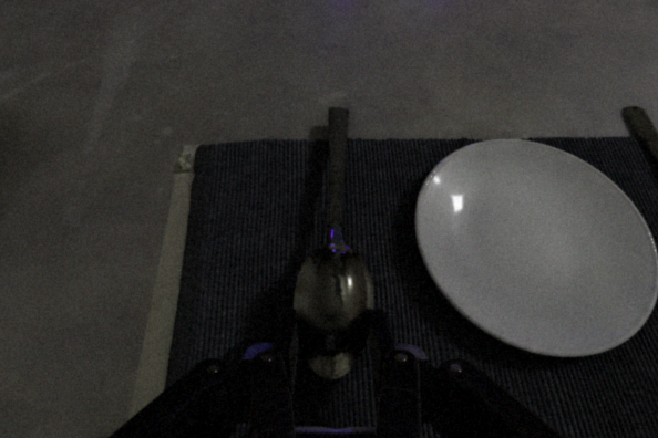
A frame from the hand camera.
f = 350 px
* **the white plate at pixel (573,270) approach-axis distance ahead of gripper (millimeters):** 35
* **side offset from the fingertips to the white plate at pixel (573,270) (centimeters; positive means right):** 14.1
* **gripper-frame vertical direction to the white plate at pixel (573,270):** up
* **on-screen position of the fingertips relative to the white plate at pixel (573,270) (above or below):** below
